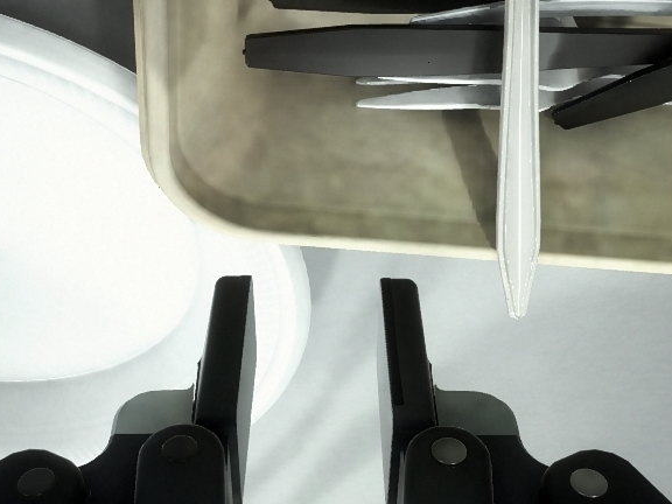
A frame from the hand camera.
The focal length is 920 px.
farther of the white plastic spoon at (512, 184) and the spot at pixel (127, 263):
the spot at pixel (127, 263)
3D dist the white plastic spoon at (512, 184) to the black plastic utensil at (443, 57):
3.3 cm
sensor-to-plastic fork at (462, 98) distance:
21.9 cm
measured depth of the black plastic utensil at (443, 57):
20.9 cm
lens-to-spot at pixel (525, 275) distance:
22.0 cm
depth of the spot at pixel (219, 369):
14.4 cm
